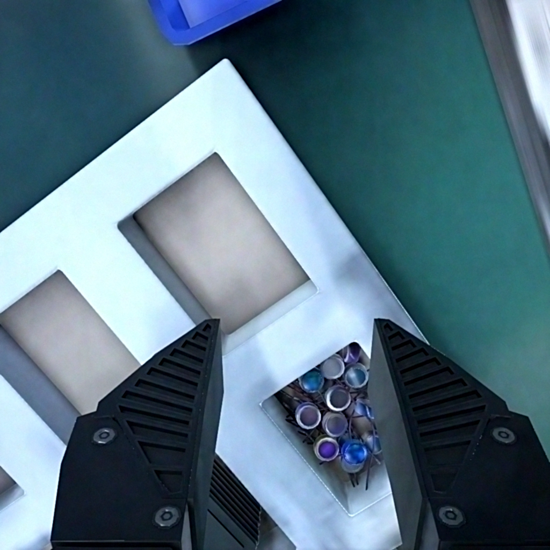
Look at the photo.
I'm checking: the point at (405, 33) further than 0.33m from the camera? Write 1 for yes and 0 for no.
0
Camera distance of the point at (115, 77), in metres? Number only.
0.211
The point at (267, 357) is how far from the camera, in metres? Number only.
0.211
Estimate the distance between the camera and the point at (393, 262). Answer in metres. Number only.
0.229
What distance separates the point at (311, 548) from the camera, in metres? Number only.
0.232
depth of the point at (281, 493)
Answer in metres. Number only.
0.225
